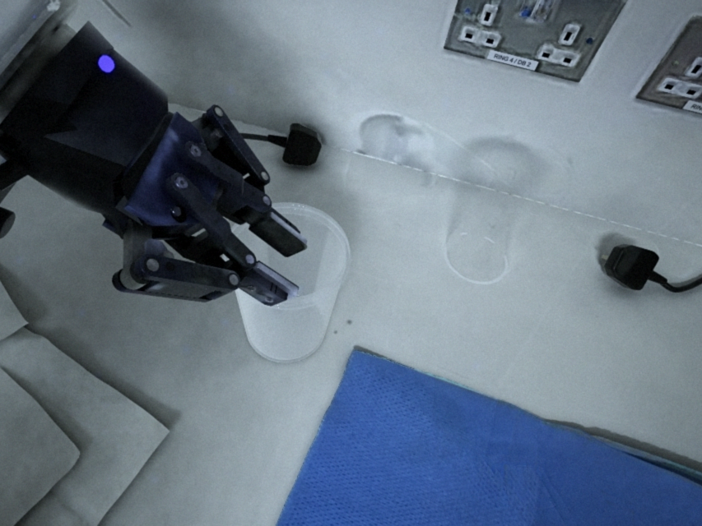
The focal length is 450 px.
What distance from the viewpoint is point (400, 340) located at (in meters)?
0.463

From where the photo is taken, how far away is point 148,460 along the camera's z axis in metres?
0.368

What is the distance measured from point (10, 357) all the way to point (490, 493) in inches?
16.97

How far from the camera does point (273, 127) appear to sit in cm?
63.0

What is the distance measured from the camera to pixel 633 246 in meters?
0.516

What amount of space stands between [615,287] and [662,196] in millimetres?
130

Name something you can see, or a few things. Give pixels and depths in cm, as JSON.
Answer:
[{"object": "black plug", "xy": [630, 274], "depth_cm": 52.1}]

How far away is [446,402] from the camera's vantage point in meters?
0.428

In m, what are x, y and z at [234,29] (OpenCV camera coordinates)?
(-0.138, -0.277, 0.532)

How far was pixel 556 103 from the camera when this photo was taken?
19.93 inches

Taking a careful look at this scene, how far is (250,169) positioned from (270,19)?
0.310m

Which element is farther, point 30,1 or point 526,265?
point 526,265

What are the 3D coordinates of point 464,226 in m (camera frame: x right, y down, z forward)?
(0.142, -0.046, 0.570)

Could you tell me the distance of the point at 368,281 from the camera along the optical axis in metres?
0.502

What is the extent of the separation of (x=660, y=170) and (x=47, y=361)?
0.672 m

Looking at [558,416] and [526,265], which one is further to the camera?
[526,265]

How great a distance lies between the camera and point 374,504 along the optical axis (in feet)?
1.209
